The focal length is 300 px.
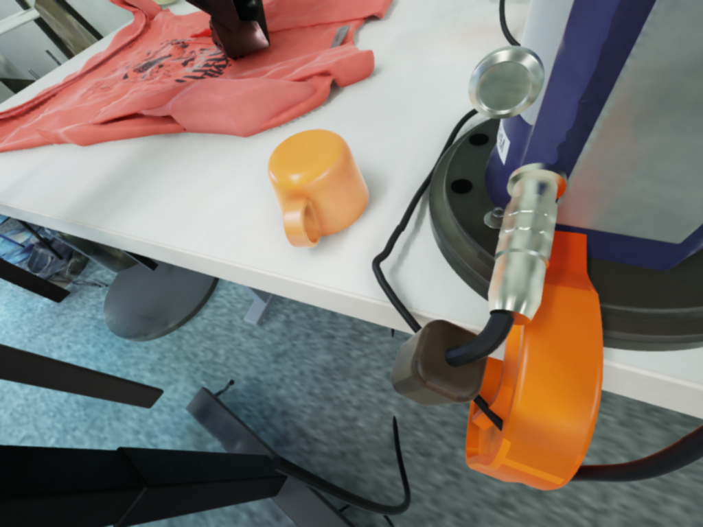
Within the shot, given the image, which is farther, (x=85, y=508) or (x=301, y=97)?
(x=85, y=508)

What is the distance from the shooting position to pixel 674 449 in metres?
0.067

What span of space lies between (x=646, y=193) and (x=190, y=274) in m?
1.383

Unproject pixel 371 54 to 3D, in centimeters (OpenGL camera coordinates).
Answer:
(1.8, 18.9, -26.9)

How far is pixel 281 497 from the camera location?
2.300ft

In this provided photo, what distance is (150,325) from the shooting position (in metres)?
1.140

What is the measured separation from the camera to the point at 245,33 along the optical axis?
33.5 centimetres

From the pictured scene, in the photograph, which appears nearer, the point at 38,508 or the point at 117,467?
the point at 38,508

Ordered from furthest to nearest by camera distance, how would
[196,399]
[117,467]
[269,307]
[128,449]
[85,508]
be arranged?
1. [269,307]
2. [196,399]
3. [128,449]
4. [117,467]
5. [85,508]

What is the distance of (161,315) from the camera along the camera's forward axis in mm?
1154

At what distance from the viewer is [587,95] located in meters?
0.080

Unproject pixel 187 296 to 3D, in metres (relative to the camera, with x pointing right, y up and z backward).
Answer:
(-0.649, -0.132, -1.180)

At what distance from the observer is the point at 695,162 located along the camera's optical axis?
0.081 m

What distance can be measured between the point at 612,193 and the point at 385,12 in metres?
0.378

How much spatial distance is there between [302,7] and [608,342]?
0.483 m

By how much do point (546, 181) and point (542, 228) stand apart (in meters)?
0.020

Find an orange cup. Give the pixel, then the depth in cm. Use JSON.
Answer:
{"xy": [314, 179], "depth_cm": 15.6}

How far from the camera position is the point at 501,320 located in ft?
0.275
